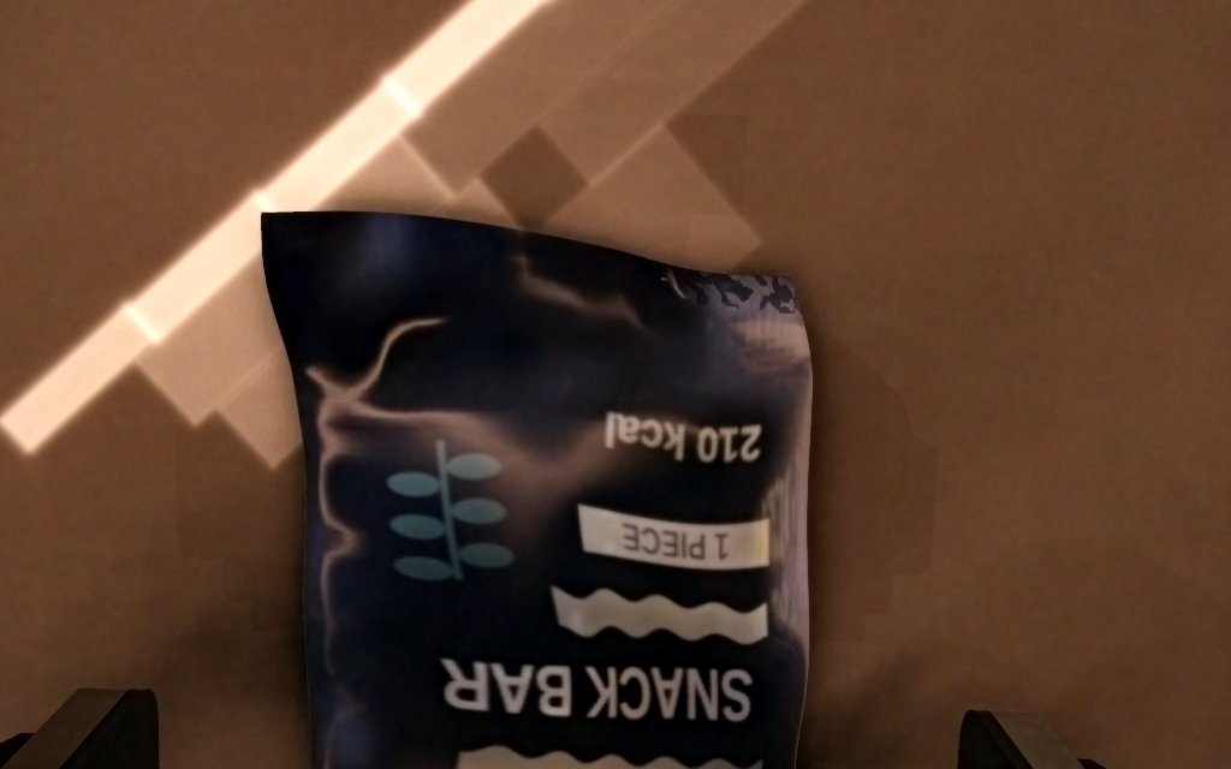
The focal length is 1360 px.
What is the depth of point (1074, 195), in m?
0.17
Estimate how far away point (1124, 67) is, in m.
0.17
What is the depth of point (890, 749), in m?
0.18
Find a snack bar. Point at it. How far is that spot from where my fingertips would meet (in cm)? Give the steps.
Where the fingertips would meet: at (562, 760), depth ~ 15.0 cm
Snack bar: at (463, 578), depth ~ 16.4 cm
Forward = object depth - fingertip depth = 16.4 - 15.0 = 1.4 cm
Right of the fingertips ~ -1.2 cm
Down from the fingertips ~ -1.8 cm
Distance = sqrt(forward**2 + right**2 + down**2) = sqrt(1.4**2 + (-1.2)**2 + (-1.8)**2) = 2.6 cm
